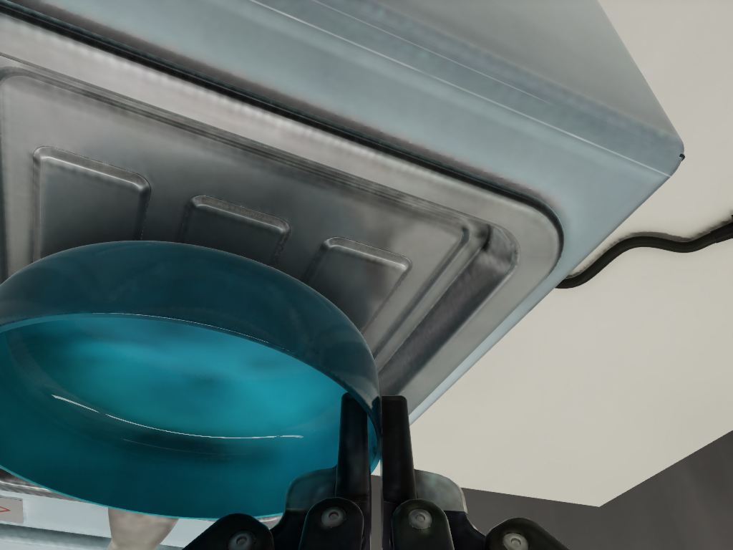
Of the black power cord located at 719,233 and point 457,211, which has the smaller depth? point 457,211
From the camera, how far is point 661,467, in mm? roughly 714 millimetres
What's the depth of point 461,144 in this frame, in mm? roughly 118 millimetres
